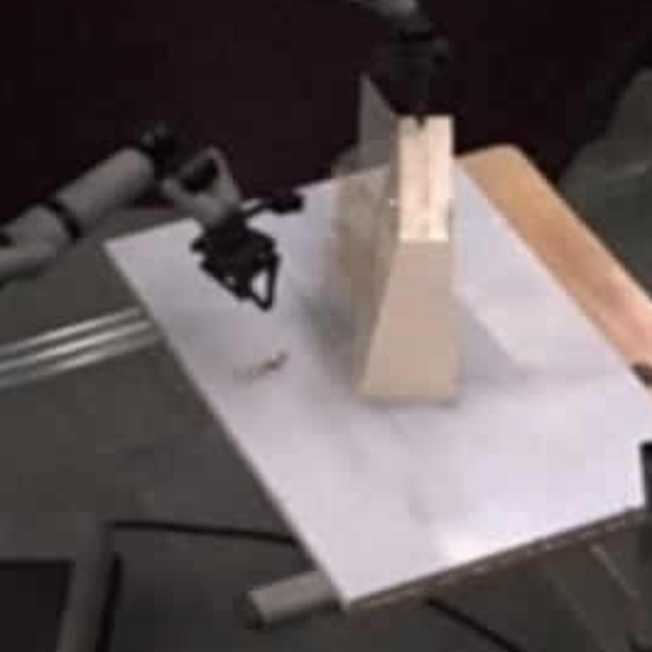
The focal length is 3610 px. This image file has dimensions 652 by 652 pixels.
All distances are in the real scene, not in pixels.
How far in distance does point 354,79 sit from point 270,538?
3.137 ft

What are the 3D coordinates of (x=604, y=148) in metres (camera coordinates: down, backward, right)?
(-0.303, -6.144, 0.475)

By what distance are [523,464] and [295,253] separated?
533 mm

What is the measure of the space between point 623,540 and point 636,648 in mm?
827

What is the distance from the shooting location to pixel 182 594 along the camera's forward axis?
17.260ft

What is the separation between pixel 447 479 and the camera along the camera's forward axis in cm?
436.9

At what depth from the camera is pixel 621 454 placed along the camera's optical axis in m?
4.393

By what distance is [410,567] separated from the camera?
4.243m

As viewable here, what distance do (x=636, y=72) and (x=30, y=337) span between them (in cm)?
107.1

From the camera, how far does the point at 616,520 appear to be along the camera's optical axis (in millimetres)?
4311

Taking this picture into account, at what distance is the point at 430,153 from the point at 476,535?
50.9 centimetres

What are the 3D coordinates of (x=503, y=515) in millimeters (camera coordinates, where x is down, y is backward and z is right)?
(227, -4310, 212)

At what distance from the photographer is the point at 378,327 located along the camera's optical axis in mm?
4422

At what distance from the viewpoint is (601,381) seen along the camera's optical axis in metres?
4.512

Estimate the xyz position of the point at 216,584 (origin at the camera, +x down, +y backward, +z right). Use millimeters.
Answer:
(376, -5275, -158)

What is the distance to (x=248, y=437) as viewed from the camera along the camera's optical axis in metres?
4.448

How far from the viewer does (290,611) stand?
5.186 metres
